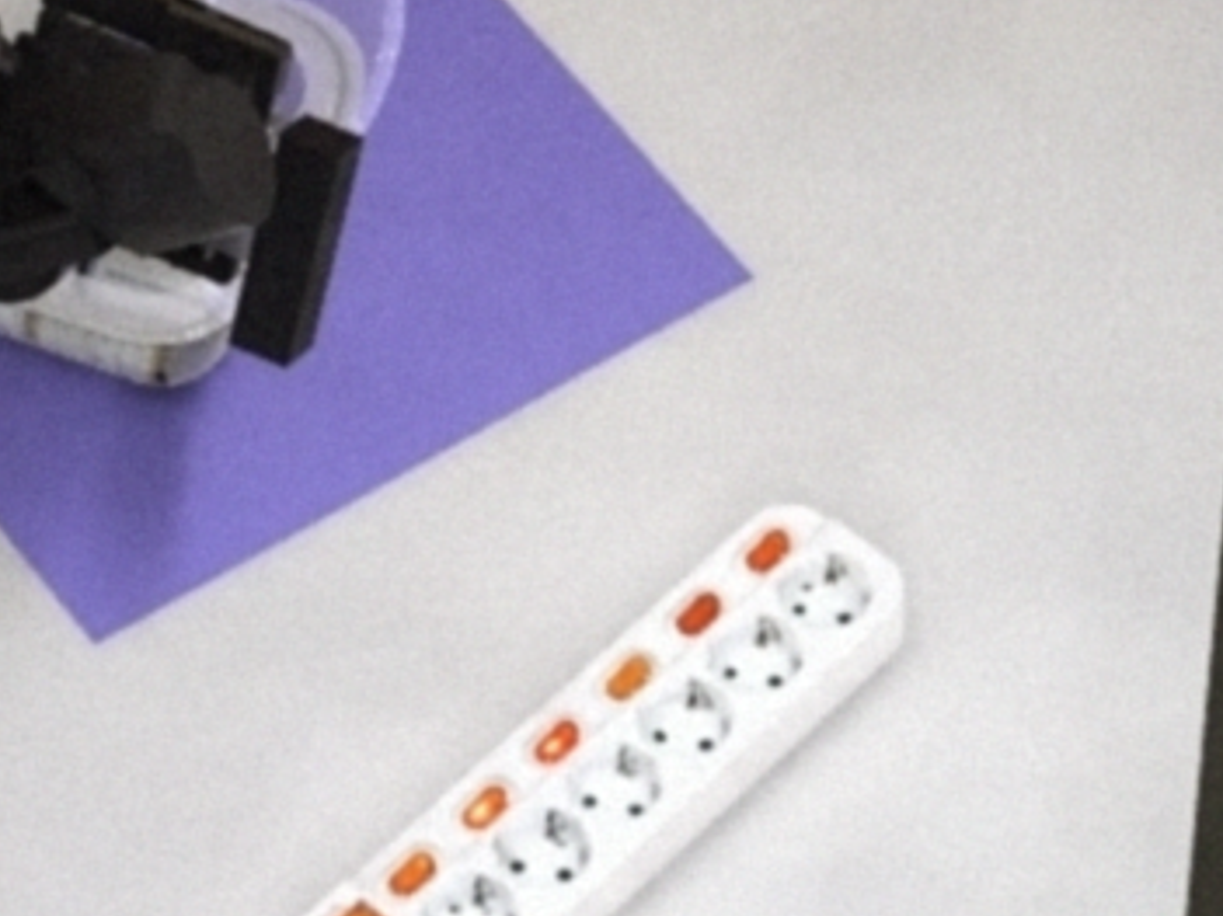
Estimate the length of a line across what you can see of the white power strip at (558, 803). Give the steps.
True size ≈ 8.0 cm
Edges: (502, 742), (637, 889)
Size in pixels = sqrt((637 - 502)^2 + (889 - 742)^2) = 200 px
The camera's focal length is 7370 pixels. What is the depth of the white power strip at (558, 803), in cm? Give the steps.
Distance = focal length * true size / size in pixels = 7370 * 8.0 / 200 = 294.8 cm
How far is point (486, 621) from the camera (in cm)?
300.6
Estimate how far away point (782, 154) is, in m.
3.14
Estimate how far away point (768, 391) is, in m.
3.07
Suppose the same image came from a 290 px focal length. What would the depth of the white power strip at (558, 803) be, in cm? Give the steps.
Distance = focal length * true size / size in pixels = 290 * 8.0 / 200 = 11.6 cm
